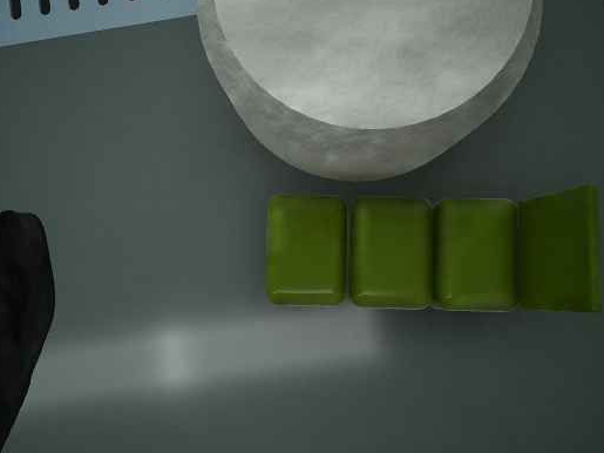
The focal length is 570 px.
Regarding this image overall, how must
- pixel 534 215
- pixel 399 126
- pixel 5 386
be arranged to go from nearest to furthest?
1. pixel 5 386
2. pixel 399 126
3. pixel 534 215

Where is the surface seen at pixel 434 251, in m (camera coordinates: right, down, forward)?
(0.040, 0.008, 0.174)

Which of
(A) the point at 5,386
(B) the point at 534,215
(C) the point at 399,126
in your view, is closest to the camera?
(A) the point at 5,386

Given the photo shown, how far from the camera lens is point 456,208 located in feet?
0.56

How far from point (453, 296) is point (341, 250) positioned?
3.5 centimetres

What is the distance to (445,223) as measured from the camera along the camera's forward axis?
17.1 centimetres

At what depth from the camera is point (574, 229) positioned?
148 mm

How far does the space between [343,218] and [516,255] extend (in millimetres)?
52

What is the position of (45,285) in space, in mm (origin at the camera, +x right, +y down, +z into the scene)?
(-39, 9, 84)

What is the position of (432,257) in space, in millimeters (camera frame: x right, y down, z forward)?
(40, 10, 177)

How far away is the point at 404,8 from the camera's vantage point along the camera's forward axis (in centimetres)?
13.9

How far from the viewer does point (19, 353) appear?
0.08 meters

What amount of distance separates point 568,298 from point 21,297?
129mm

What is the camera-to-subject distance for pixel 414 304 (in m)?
0.17

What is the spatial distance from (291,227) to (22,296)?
10.0 centimetres

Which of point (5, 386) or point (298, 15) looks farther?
point (298, 15)

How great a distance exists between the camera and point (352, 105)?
0.455 ft

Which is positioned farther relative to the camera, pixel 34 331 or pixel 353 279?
pixel 353 279

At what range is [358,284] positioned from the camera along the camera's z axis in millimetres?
169

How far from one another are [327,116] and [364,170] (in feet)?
0.09

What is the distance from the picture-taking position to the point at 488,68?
14.0cm

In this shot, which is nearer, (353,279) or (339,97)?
(339,97)
